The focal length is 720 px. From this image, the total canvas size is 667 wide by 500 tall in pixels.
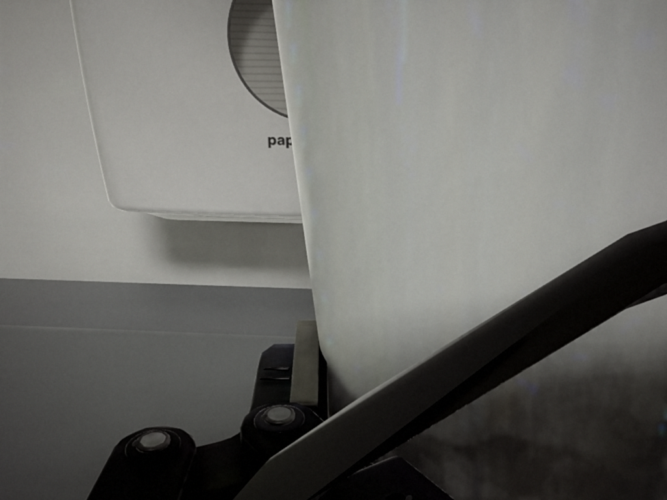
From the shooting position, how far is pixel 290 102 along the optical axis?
119mm

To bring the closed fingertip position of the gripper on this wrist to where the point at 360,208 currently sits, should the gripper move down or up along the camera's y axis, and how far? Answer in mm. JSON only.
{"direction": "up", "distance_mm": 28}

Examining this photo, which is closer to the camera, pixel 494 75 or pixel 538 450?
pixel 494 75

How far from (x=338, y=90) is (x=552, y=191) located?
0.033 meters

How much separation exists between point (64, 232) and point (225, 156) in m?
0.225

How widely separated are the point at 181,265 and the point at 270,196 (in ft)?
0.609

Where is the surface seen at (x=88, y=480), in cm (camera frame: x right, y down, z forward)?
(-7.0, 6.6, 20.7)

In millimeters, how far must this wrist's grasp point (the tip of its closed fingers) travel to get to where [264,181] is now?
210

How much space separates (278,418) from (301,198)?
38 millimetres

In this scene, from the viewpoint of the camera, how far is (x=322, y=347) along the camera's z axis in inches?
5.31

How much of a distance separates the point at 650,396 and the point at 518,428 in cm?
2.0

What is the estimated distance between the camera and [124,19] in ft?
1.116

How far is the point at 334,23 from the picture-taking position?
0.099 metres

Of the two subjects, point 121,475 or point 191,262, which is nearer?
point 121,475

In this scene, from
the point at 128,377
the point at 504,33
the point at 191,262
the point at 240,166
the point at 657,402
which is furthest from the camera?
the point at 191,262

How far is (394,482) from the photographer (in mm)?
88

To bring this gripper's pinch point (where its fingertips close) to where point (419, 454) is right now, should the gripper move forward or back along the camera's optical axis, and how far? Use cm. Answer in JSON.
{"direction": "back", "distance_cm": 4.8}

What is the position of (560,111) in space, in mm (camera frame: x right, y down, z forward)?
(28, -17, 88)

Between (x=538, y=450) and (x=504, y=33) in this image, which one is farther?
(x=538, y=450)

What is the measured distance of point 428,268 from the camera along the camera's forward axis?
10.3cm

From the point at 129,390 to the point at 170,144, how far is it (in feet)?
0.467

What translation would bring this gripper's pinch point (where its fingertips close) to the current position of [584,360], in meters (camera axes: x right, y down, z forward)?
(0.001, -0.006, -0.063)

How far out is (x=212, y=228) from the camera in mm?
510

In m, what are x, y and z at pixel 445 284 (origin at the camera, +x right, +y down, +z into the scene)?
(0.016, 0.005, 0.102)

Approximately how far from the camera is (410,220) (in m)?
0.101

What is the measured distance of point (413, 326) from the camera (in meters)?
0.108

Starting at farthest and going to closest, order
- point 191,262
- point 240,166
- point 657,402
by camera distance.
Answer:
point 191,262 → point 240,166 → point 657,402
